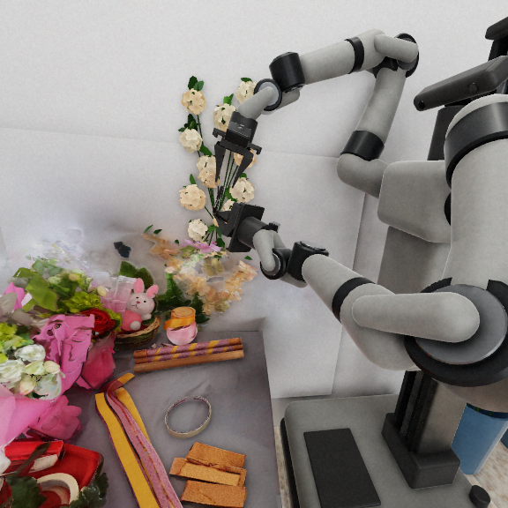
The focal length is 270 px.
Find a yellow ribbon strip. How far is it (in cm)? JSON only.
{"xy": [138, 474], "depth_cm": 39.8}
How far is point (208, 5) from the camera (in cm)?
59.6
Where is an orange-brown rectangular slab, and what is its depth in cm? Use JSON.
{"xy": [218, 497], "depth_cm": 37.7}
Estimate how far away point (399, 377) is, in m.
1.051
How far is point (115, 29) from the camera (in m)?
0.585
